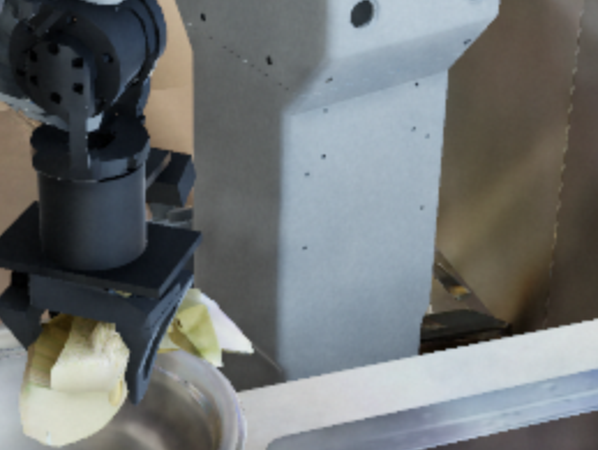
Say the depth of the point at (520, 70). (Unit: metres)
Answer: I'd estimate 2.46 metres.
Please report how much more distance separates the camera from the point at (308, 278) than from the point at (176, 190). (Unit: metres)
Answer: It's 0.54 metres deeper.
How far does the camera sit from the point at (72, 446)? (Unit: metres)
Answer: I'd estimate 1.24 metres.
Where along the depth axis is the point at (559, 400), counting from the camera? (Unit: metres)
Answer: Maybe 1.32 metres.
